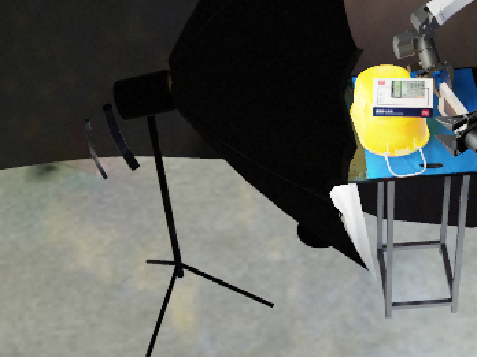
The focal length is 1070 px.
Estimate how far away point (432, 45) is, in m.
3.270
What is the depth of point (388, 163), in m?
3.147
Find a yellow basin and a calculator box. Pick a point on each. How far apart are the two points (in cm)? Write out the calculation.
Yellow basin: at (394, 134), depth ≈ 313.9 cm
Calculator box: at (409, 101), depth ≈ 308.5 cm
Offset across the image ≈ 9.7 cm
Depth offset = 313.9 - 308.5 = 5.4 cm
Straight-line distance = √(offset across the image² + depth offset²) = √(9.7² + 5.4²) = 11.1 cm
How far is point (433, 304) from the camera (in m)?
3.694
